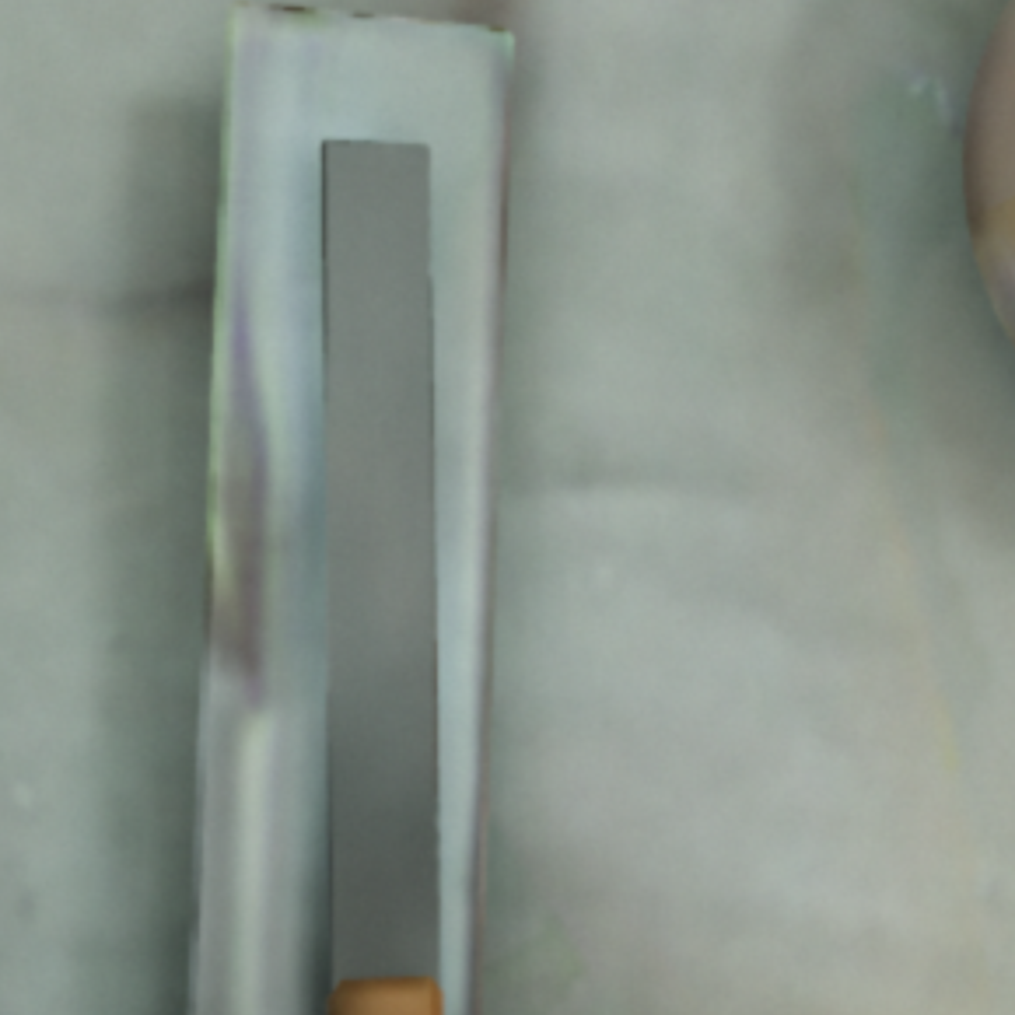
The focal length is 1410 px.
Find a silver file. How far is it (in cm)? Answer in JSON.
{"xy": [376, 740], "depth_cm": 14.7}
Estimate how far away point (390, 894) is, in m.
0.15
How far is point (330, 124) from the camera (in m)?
0.15
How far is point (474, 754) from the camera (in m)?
0.15
